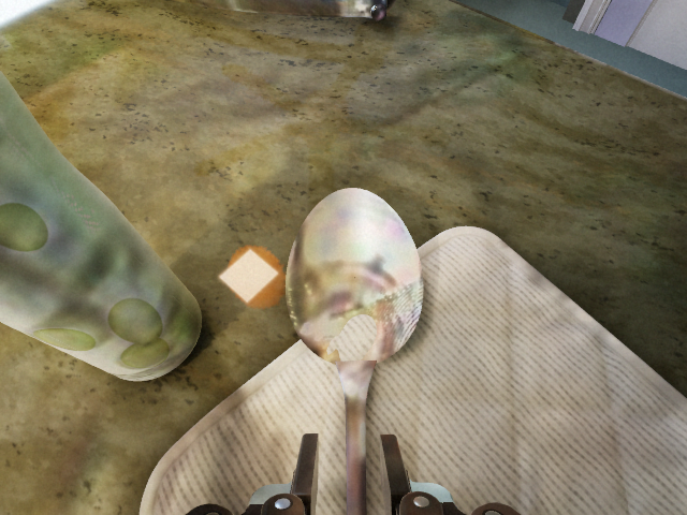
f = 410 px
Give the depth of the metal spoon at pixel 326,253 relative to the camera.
Maybe 21.7cm.
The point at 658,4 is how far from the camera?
121.8cm.
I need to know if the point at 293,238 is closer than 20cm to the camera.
no
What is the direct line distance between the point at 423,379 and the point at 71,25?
Close to 41.0cm.
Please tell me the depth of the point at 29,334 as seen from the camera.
Somewhere near 13.9cm.
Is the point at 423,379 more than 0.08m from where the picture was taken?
yes
